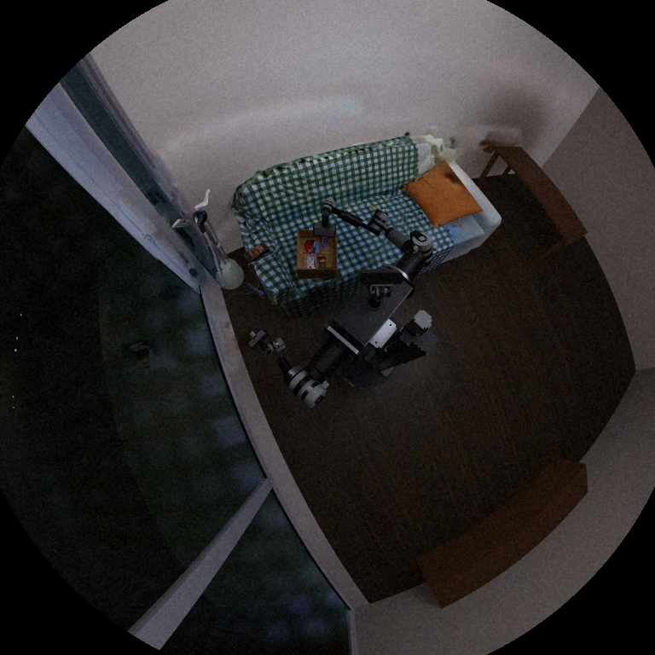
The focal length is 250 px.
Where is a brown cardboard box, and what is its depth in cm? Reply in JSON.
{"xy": [333, 255], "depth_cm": 170.8}
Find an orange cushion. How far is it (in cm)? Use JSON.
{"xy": [451, 204], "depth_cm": 164.2}
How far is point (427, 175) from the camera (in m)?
1.72
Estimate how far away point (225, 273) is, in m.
1.89
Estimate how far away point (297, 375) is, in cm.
100.7
